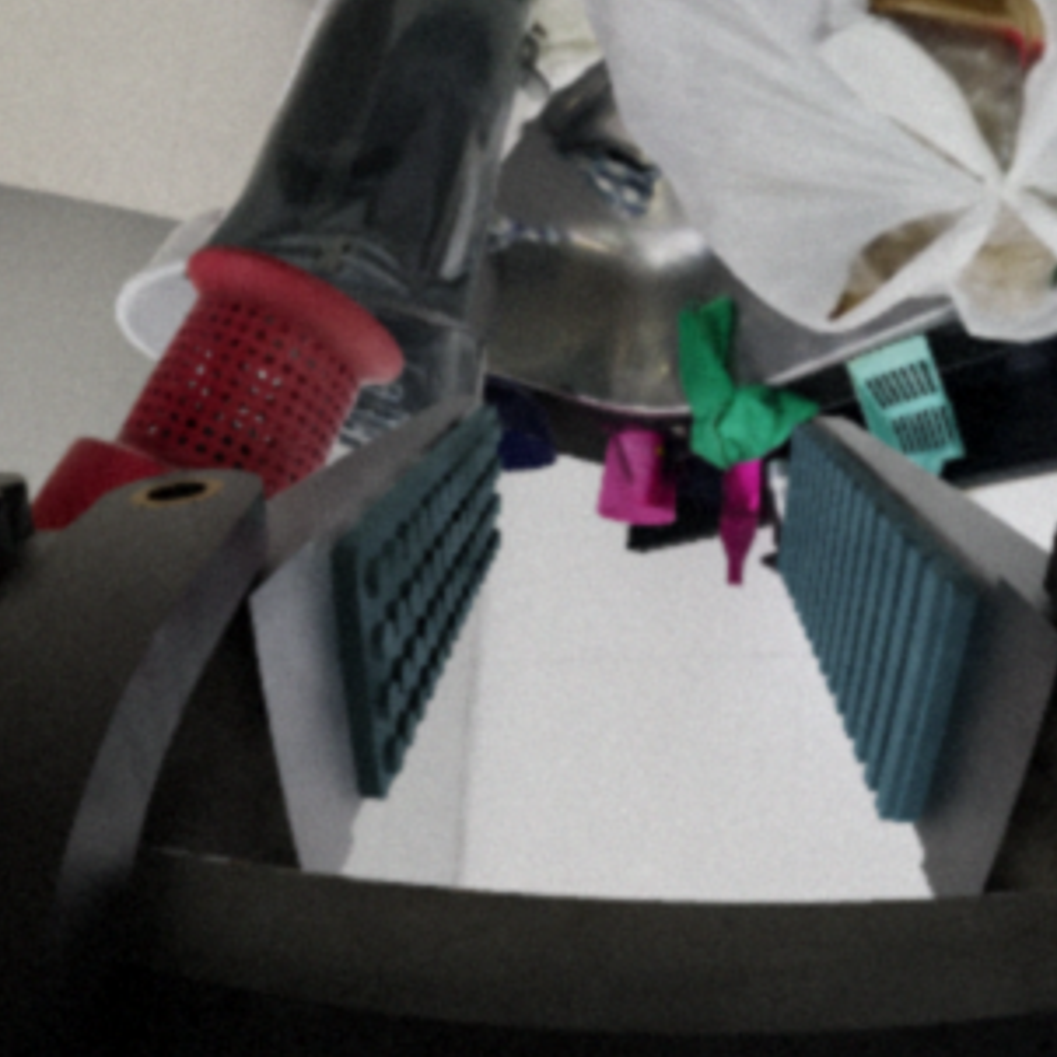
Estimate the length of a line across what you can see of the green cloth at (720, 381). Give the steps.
Physical span ≈ 16.1 cm
Endpoints: (679, 328), (773, 449)
Apparent span = √((773 − 679)² + (449 − 328)²) = 153 px
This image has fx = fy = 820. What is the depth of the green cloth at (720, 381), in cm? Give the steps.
Distance = focal length × physical span / apparent span = 820 × 16.1 / 153 = 86.3 cm
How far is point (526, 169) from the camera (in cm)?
76.3
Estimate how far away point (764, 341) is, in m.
0.771
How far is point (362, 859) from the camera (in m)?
1.374
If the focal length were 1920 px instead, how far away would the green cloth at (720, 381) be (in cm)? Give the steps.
Distance = focal length × physical span / apparent span = 1920 × 16.1 / 153 = 202.0 cm
